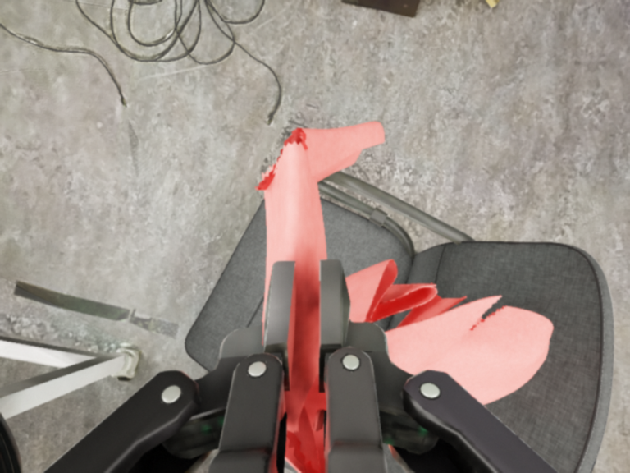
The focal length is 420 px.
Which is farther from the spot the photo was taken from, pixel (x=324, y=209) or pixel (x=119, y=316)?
pixel (x=119, y=316)
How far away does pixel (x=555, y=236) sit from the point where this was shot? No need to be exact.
approx. 1.5 m
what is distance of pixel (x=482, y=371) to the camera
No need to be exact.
approx. 0.2 m
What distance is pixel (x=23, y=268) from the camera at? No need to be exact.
approx. 1.5 m
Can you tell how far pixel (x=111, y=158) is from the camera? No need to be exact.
approx. 1.5 m
